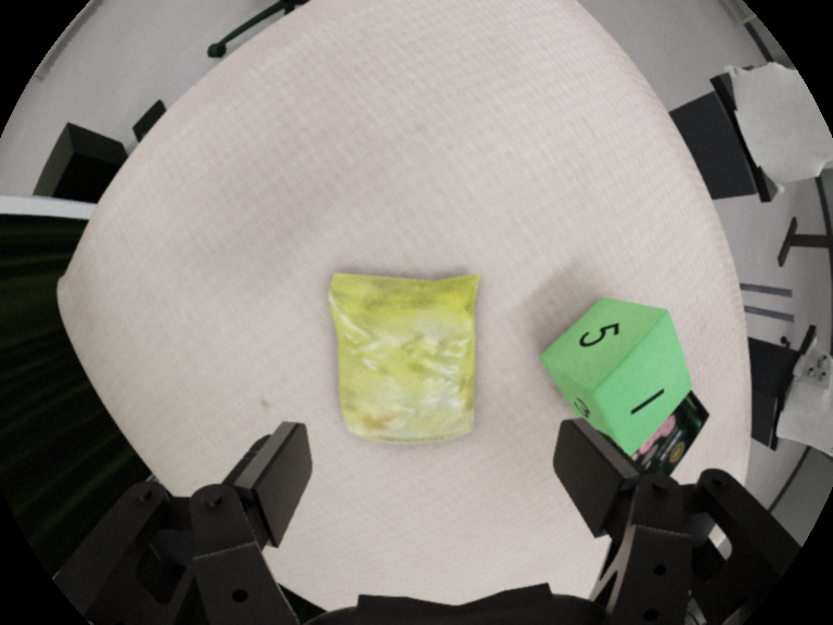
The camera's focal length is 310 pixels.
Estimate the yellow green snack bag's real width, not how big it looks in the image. 0.08 metres
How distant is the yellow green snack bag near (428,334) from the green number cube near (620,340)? 0.11 metres
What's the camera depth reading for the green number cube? 0.15 metres
